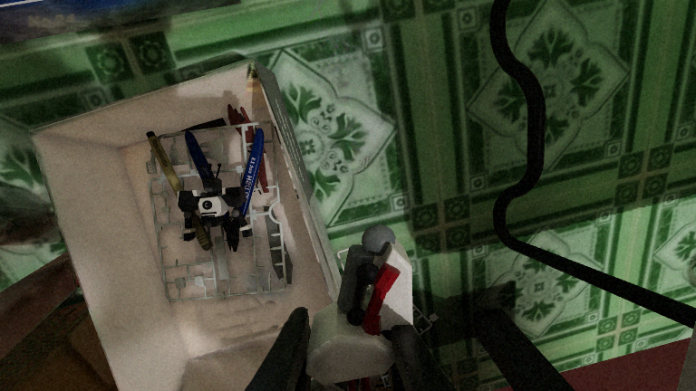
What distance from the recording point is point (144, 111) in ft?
0.84

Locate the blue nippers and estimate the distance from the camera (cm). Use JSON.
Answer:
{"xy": [255, 160], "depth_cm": 29.7}

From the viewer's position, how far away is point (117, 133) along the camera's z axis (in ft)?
0.92

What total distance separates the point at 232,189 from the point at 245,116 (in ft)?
0.27

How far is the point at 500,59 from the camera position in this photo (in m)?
0.31

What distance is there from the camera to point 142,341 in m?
0.28

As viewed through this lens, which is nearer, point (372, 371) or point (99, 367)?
point (372, 371)

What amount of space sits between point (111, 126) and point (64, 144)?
0.139 ft

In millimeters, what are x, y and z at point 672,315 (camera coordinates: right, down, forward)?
(252, 93, 223)

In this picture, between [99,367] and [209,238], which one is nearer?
[209,238]

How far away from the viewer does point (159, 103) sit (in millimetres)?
252

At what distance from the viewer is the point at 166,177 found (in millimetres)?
306

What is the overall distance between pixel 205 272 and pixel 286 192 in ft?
0.42

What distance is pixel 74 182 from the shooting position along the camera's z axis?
25.7 cm

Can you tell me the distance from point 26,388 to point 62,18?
33.3 centimetres

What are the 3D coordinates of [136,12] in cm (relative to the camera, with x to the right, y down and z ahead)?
(-18.9, -16.4, 25.7)

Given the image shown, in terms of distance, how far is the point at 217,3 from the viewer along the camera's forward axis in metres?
0.27

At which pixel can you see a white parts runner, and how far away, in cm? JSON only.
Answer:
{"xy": [198, 281], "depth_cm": 31.3}

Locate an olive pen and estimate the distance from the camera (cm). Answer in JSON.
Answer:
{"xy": [154, 145], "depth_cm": 29.2}

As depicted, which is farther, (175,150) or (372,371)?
(175,150)
